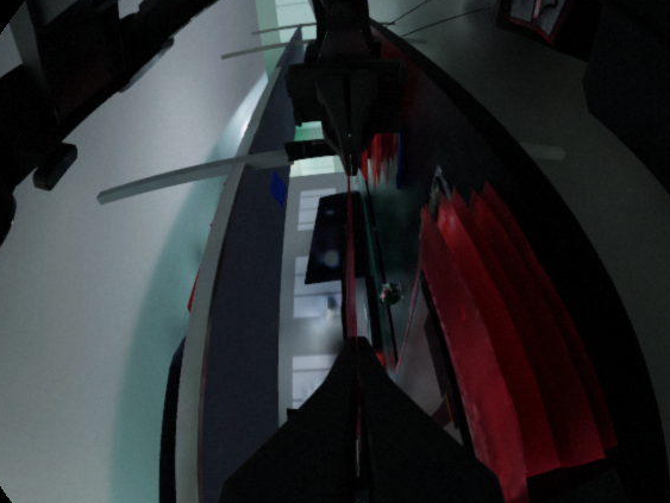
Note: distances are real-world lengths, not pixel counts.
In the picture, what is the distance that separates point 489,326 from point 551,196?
0.336 feet

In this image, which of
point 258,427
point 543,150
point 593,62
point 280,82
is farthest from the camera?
point 280,82

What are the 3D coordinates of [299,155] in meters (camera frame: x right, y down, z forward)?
(-0.110, -0.293, 0.840)

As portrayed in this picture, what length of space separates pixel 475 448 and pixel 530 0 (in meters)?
1.05

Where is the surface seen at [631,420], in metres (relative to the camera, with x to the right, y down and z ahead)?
(0.138, 0.079, 0.064)

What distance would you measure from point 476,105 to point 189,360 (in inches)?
23.83

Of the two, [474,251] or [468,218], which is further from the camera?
[468,218]

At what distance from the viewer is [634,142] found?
0.34 meters

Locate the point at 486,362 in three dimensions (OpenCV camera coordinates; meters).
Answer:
(0.069, 0.051, 0.113)

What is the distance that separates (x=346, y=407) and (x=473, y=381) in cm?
9.9

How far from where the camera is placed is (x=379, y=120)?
0.778ft

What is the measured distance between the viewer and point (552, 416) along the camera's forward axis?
9.0 cm

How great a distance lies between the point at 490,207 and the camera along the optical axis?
200mm

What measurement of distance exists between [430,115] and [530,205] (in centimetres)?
22.0

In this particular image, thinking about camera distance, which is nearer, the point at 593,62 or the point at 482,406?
the point at 482,406

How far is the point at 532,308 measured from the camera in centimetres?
14.0

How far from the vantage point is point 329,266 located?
4.538 feet

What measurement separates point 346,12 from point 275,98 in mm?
1548

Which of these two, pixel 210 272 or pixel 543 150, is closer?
pixel 210 272

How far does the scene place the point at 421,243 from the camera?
0.20 meters

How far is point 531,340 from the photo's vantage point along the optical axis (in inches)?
4.55

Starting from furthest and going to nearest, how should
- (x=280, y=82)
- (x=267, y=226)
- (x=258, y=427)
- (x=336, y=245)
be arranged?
(x=280, y=82)
(x=336, y=245)
(x=267, y=226)
(x=258, y=427)

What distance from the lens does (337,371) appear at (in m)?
0.07
